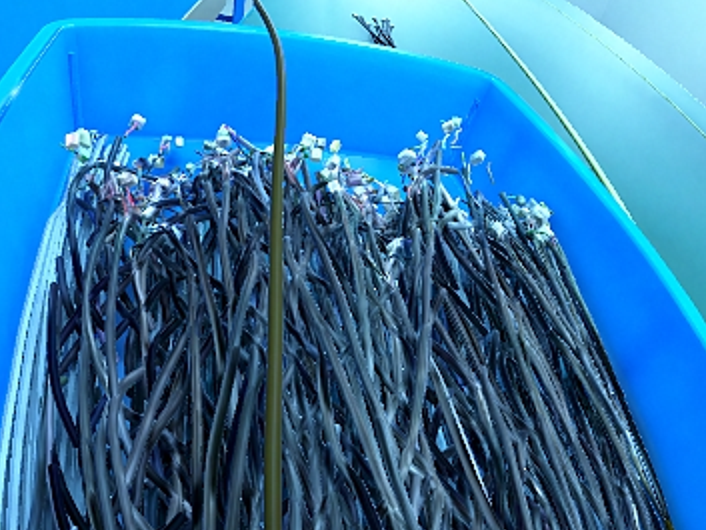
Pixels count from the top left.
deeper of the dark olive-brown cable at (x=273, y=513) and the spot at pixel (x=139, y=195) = the spot at pixel (x=139, y=195)
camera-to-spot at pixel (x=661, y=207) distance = 19 in
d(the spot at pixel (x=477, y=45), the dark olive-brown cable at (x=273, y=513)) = 31 in
